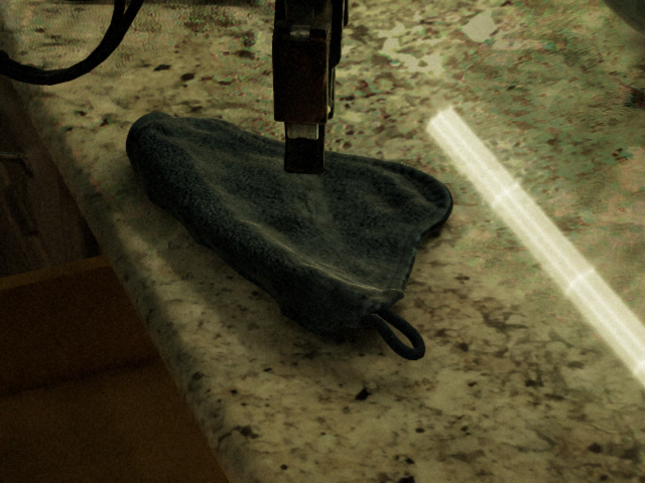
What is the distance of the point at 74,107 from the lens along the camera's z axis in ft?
4.342

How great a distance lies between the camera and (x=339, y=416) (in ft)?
3.481

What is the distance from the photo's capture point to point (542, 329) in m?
1.123

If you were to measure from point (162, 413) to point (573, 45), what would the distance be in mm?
379

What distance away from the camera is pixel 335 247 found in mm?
1174

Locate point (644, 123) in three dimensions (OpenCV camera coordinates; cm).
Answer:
(20.9, -7.7, 130.5)

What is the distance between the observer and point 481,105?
132.4cm

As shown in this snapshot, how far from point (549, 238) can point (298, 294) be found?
17.3 centimetres

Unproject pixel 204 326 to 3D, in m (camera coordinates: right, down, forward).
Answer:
(-0.066, 0.048, 1.126)

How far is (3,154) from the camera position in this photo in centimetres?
150.3

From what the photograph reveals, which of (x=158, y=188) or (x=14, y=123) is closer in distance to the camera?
(x=158, y=188)

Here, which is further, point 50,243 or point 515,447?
point 50,243

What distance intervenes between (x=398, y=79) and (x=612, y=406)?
0.361m

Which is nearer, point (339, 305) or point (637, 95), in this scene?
point (339, 305)

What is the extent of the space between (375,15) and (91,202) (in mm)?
294

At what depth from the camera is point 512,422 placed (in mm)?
1056

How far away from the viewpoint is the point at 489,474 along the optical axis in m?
1.022
